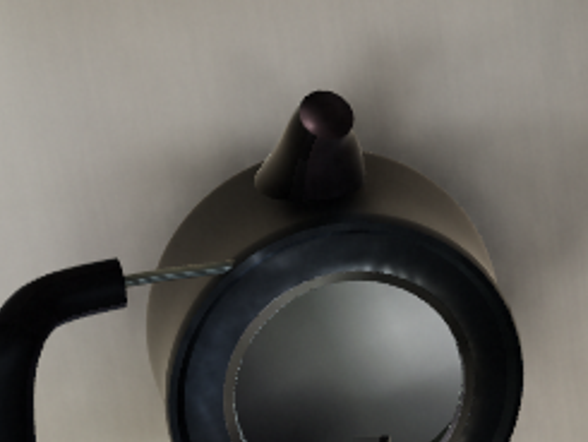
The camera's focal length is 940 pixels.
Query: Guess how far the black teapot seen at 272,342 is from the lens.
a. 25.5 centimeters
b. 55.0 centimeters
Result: a. 25.5 centimeters
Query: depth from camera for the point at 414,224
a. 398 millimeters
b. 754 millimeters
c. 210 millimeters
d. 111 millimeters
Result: c. 210 millimeters
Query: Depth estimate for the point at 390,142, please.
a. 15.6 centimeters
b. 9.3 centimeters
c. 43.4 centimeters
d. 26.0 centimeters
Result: d. 26.0 centimeters
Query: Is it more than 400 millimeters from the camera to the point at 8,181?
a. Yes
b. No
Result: b. No
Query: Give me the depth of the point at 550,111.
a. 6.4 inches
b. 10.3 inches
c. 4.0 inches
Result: b. 10.3 inches
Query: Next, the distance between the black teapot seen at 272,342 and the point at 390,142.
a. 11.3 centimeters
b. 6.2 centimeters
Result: b. 6.2 centimeters
